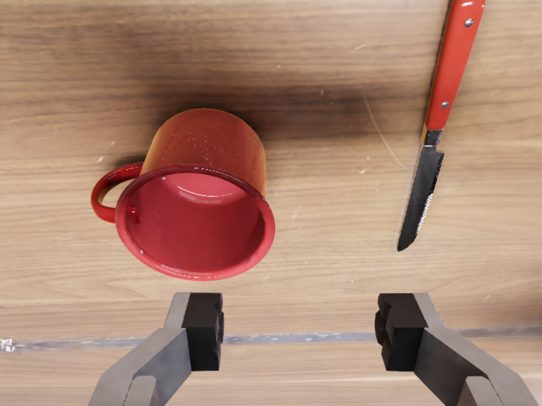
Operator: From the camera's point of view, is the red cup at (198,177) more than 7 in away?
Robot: yep
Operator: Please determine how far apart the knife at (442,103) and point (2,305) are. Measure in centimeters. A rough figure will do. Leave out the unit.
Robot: 44
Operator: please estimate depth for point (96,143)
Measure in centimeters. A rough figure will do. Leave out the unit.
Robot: 29
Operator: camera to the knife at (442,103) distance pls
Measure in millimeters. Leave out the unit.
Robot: 265
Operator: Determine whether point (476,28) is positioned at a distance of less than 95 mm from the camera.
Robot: nope
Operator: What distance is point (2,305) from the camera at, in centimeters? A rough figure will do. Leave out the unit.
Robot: 41
